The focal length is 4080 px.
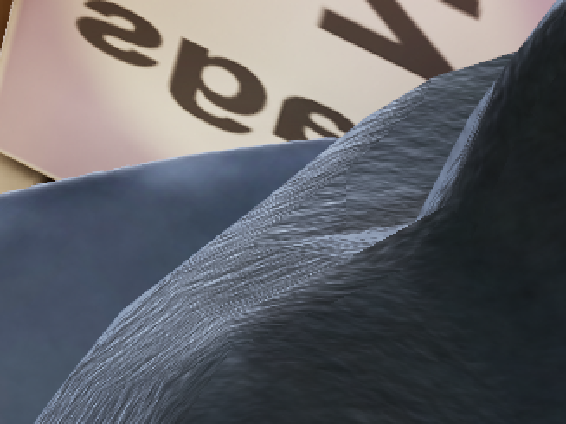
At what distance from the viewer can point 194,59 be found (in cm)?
43.3

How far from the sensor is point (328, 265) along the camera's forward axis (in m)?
0.296

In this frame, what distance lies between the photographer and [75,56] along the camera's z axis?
44.0 cm

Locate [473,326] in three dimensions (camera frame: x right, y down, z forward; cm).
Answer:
(1.3, 0.8, 28.3)

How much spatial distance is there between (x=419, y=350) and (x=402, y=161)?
0.061 metres

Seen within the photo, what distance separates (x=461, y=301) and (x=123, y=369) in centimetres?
2.8

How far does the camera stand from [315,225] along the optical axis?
318 millimetres

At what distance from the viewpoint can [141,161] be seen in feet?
1.464

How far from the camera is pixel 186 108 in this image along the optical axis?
1.437ft

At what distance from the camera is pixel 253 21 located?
16.77 inches

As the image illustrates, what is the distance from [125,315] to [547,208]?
0.045m

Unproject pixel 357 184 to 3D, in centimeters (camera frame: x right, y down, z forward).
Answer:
(0.6, -0.2, 33.1)

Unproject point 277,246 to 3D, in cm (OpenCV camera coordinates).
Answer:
(0.0, 0.3, 31.1)

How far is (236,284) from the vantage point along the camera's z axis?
0.303 meters

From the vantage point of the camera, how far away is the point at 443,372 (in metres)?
0.276
